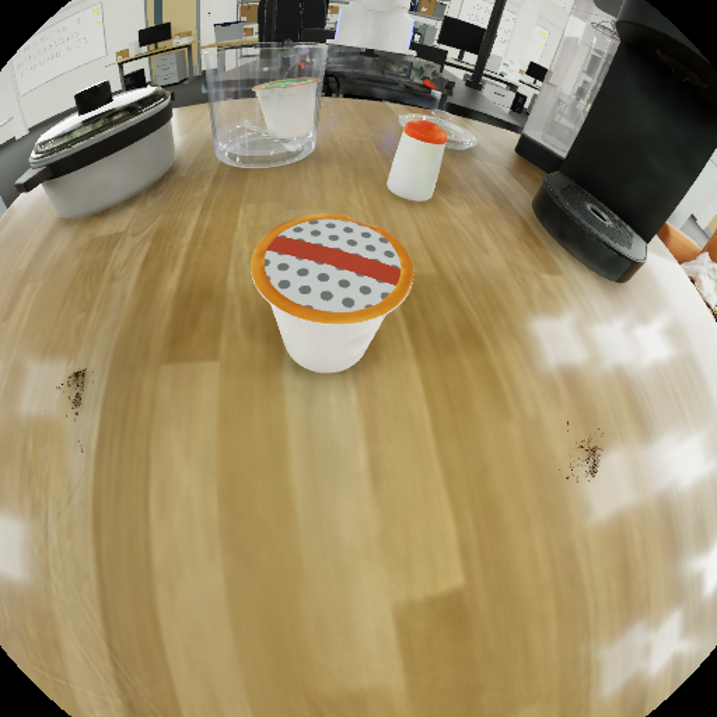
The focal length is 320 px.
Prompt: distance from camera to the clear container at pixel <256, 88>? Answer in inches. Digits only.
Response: 5.5

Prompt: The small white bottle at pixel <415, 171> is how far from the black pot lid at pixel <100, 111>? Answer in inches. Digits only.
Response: 9.0

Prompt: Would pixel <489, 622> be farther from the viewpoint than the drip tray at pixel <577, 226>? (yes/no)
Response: No

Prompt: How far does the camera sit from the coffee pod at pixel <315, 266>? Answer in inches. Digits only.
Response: 3.6

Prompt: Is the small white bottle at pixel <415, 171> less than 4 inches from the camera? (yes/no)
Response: No

